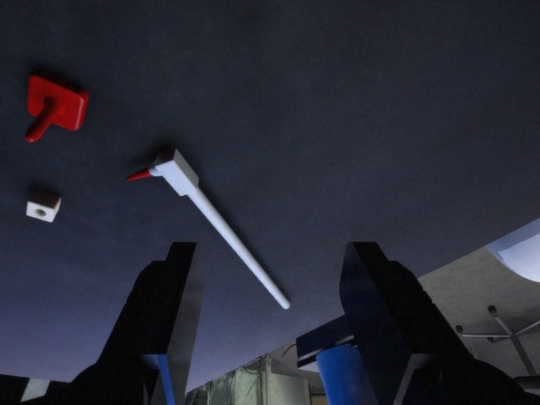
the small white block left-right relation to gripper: left
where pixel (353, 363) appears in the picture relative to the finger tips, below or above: below
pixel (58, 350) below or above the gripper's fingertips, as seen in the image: below
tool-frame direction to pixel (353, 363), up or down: down
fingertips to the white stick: 4.6in
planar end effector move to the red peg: left: 4.2in / up: 1.2in
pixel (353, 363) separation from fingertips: 16.2in
